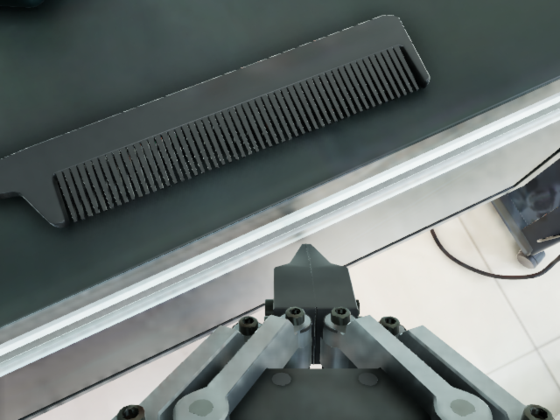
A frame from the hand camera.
**From the camera, how far is the black comb @ [361, 52]?
(A) 40 mm (B) 80 mm (C) 20 mm (D) 161 mm**
D

**what depth is pixel [190, 154] at
(A) 212 mm (B) 151 mm**
B

**closer one? pixel [215, 315] / pixel [95, 292]
(A) pixel [95, 292] (B) pixel [215, 315]**
A

**Distance of pixel [280, 313] from the lens?
(A) 301 mm (B) 154 mm (C) 79 mm (D) 588 mm**
B

**Say how far pixel [190, 154] is from the black comb @ [361, 52].
(A) 23 mm (B) 99 mm (C) 60 mm (D) 37 mm**
C

**Next, the distance between pixel [540, 188] and pixel [280, 313].
(A) 1193 mm (B) 1868 mm (C) 2924 mm**
A

